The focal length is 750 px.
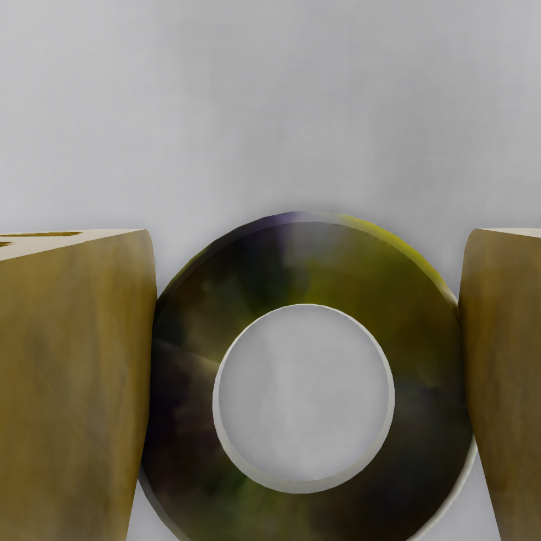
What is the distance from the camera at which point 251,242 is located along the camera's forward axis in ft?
0.240

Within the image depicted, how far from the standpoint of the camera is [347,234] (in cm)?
7.3

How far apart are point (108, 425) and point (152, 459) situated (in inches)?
0.63

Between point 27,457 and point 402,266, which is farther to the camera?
point 402,266

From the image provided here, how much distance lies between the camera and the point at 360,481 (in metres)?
0.073

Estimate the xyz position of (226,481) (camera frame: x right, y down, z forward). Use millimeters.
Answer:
(-4, 20, 73)

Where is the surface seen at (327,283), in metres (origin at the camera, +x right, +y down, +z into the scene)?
(0.006, 0.001, 0.073)

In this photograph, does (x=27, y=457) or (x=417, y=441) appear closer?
(x=27, y=457)

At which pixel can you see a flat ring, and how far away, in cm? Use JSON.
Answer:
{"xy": [352, 282], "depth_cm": 7.3}

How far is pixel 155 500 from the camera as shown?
0.241 feet

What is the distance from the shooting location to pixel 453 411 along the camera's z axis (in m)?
0.073

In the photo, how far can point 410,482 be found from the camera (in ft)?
0.240

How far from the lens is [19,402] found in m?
0.039

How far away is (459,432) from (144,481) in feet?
0.102

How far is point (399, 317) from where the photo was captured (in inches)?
2.88
